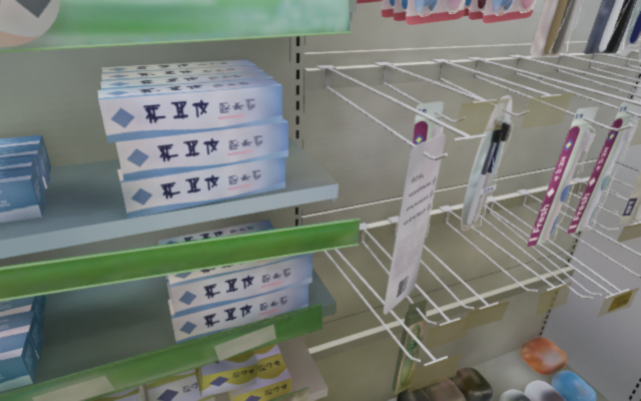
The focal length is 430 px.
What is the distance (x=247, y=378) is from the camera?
70.0 cm

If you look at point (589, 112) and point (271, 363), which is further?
point (271, 363)

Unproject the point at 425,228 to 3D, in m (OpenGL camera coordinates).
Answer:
(0.139, -0.037, -0.566)

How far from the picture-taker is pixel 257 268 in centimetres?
57.8

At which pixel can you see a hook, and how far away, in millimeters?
(536,107), 561 millimeters

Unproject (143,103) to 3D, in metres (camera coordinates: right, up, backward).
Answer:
(-0.184, 0.101, -0.445)

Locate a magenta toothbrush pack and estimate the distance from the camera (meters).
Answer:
(547,216), 0.702 meters

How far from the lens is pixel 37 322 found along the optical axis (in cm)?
56.9

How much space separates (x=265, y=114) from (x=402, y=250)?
0.235 meters

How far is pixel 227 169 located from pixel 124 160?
0.375ft

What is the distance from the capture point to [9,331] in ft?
1.746

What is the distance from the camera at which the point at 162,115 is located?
45.8 cm

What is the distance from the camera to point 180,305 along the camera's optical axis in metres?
0.553

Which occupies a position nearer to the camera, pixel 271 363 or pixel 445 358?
pixel 445 358

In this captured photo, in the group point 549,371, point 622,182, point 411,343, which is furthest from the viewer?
point 549,371

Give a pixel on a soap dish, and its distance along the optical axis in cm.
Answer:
[554,358], 134.4 cm

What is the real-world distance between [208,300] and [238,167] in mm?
185

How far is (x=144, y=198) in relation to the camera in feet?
1.595

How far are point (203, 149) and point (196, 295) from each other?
194mm

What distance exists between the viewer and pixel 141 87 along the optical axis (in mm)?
472

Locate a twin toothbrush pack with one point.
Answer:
(478, 176)
